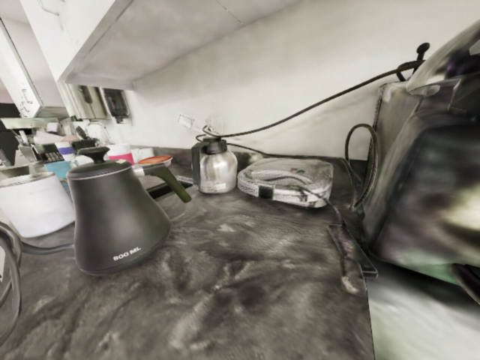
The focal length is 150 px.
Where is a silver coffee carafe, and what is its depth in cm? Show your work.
Location: (205, 156)
Endpoints: (213, 143), (215, 194)
Size in the image = √((215 − 213)² + (194 − 143)²) = 51 px
Actual size ≈ 16.2 cm
Depth = focal length × actual size / size in the image = 150 × 16.2 / 51 = 47.6 cm
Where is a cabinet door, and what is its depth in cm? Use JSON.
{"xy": [43, 28], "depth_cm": 55.5}
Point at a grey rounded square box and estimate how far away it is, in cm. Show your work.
Location: (290, 175)
Endpoints: (237, 176), (332, 185)
Size in the image = √((332 − 237)² + (185 − 176)²) = 95 px
Actual size ≈ 21.8 cm
Depth = focal length × actual size / size in the image = 150 × 21.8 / 95 = 34.4 cm
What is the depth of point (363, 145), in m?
0.409
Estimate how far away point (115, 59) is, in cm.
63.0
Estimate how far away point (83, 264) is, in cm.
22.2
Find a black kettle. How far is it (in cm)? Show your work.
Location: (129, 222)
Endpoints: (98, 175), (115, 272)
Size in the image = √((115 − 98)² + (272 − 175)²) = 98 px
Actual size ≈ 15.2 cm
Depth = focal length × actual size / size in the image = 150 × 15.2 / 98 = 23.3 cm
